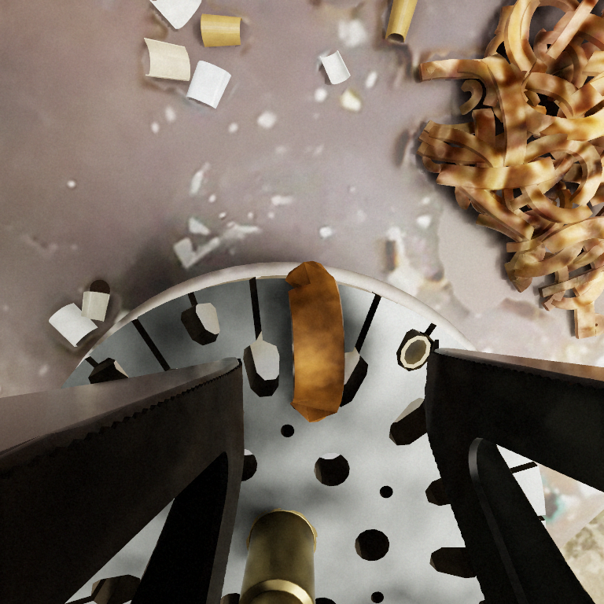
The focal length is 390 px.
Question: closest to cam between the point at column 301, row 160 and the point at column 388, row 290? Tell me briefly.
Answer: Pretty sure it's the point at column 388, row 290.

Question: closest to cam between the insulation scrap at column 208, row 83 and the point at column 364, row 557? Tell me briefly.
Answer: Pretty sure it's the point at column 364, row 557.

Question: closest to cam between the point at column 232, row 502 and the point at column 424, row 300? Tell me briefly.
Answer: Pretty sure it's the point at column 232, row 502.

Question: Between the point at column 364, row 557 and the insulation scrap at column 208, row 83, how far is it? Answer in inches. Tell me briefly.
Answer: My estimate is 7.2 in.

